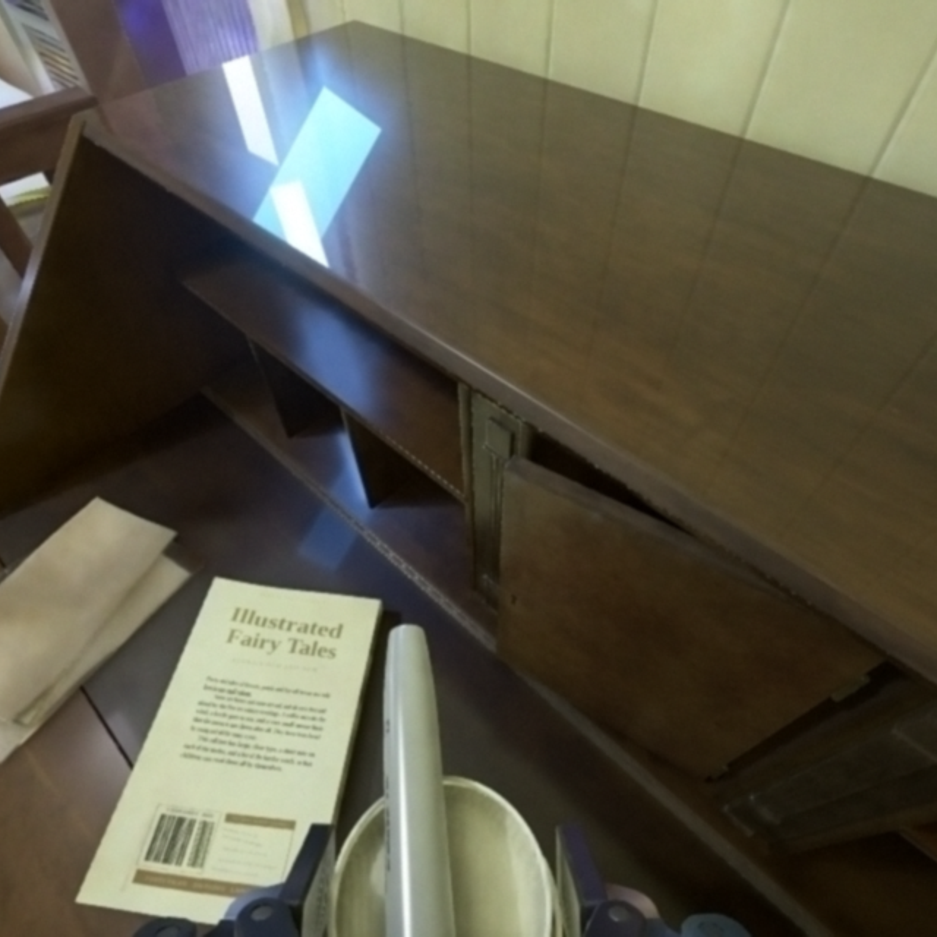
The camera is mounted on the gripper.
Judging by the wrist camera, the tool tip reaches alignment with the wooden cabinet door at (574, 621) by moving up.
The lateral offset of the beige paper at (12, 666) from the gripper fingertips is 32 cm to the left.
Relative to the jaws, the side-to-side position of the wooden cabinet door at (574, 621) is 6 cm to the right.
The approach-axis offset between the TCP and the wooden cabinet door at (574, 621) is 13 cm.
